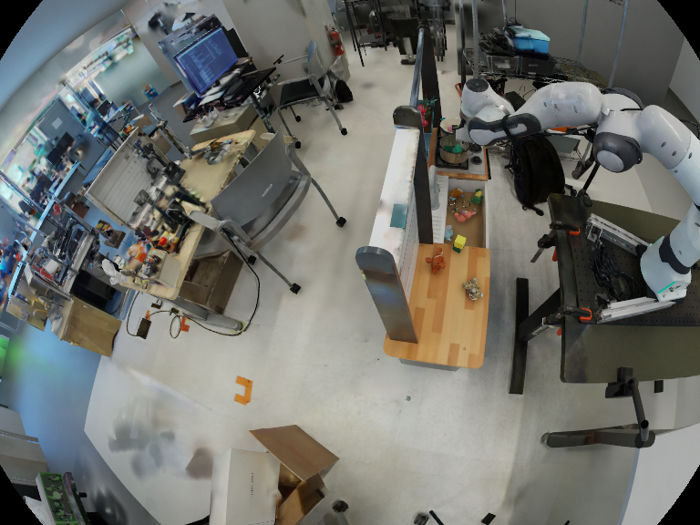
Operator: Is the chair at (248, 200) less than 50 cm from the camera? Answer in JSON.
Robot: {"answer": false}
Operator: What is the depth value of the surface at (240, 283)? I need it in centimeters. Answer in JSON.
Robot: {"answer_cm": 175.8}
Operator: Depth estimate for the surface at (509, 478), please. I need it in centimeters. Answer in JSON.
Robot: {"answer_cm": 87.1}
Operator: Give me the depth of the surface at (396, 405). I need it in centimeters. Answer in JSON.
Robot: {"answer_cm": 119.5}
Operator: Which is the far one, the surface at (505, 157) or the surface at (357, 503)? Answer in JSON.
Robot: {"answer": "surface at (505, 157)"}
